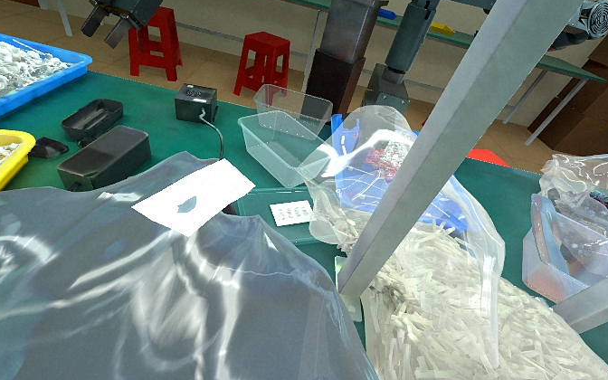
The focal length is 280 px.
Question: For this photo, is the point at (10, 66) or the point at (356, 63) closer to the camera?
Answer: the point at (10, 66)

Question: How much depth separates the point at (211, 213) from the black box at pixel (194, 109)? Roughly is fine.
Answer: 33 cm

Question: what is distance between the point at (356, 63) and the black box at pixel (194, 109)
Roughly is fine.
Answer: 57 cm

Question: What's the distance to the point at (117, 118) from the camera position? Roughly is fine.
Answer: 51 cm

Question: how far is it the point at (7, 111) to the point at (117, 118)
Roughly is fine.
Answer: 16 cm

